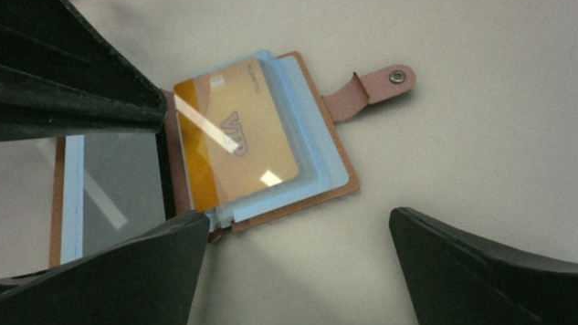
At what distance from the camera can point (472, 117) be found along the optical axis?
0.570 feet

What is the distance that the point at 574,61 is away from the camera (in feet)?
0.595

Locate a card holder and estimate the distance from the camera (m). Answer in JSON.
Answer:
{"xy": [284, 114], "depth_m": 0.168}

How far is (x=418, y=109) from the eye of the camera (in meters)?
0.181

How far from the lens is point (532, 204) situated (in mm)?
150

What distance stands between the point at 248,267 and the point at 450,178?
0.366 feet

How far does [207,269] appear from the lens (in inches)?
6.14

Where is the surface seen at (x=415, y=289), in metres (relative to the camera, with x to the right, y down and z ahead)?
(0.050, 0.050, 0.123)

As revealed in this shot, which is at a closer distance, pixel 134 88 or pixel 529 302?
pixel 529 302

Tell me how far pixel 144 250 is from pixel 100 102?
0.073 meters

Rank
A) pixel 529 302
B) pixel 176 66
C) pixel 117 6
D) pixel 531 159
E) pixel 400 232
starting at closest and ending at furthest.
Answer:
1. pixel 529 302
2. pixel 400 232
3. pixel 531 159
4. pixel 176 66
5. pixel 117 6

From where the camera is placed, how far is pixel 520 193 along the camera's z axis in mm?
152

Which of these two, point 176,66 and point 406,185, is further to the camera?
point 176,66

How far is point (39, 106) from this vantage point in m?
0.126

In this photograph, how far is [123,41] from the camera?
23.9 centimetres

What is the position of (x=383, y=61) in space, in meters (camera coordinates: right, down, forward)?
(0.061, -0.065, 0.199)

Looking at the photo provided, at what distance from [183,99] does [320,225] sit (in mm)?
108

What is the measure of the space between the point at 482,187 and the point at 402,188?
39mm
